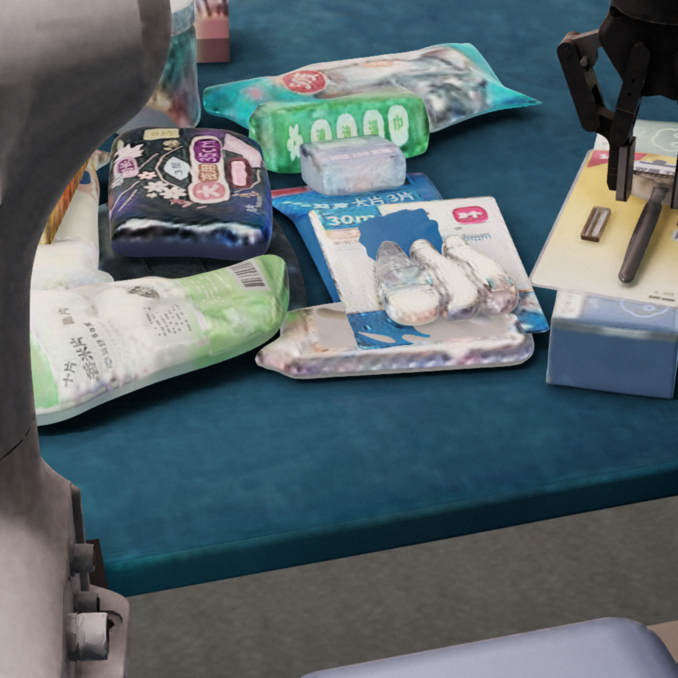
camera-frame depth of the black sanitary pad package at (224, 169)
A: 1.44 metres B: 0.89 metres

A

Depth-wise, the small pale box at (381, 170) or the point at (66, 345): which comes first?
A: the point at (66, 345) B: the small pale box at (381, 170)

A

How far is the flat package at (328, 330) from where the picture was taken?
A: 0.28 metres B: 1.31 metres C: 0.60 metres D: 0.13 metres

B

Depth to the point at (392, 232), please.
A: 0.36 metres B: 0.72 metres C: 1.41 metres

C

